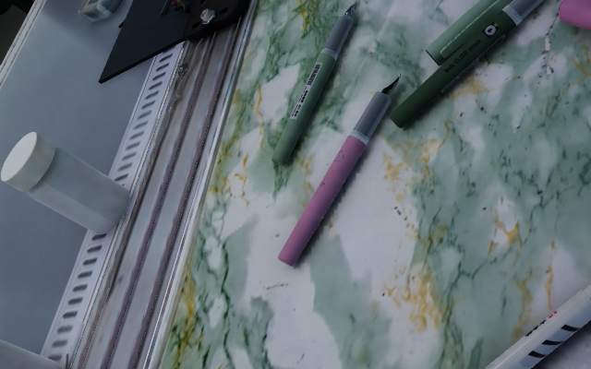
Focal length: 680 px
Q: What's the depth of the pink pen at (329, 189) in this frame? [mm]
A: Roughly 371 mm from the viewpoint.
Q: Distance of the white bottle at (76, 193) from the lens? [mm]
A: It's about 498 mm away.
Q: How far apart are the dark green pen at (477, 45) and the pink pen at (329, 189) in real space, point to point? [mm]
A: My estimate is 108 mm.
Q: How far apart are the white pen at (536, 340) and pixel (326, 295) in real space, point to point? [mm]
A: About 120 mm apart.
Q: What is the true 3D distance from pixel (273, 215) to the white bottle at (76, 193)? [mm]
A: Close to 174 mm.
Q: The dark green pen at (477, 45) vs the white pen at (536, 340): is the first one nearer the camera?
A: nope
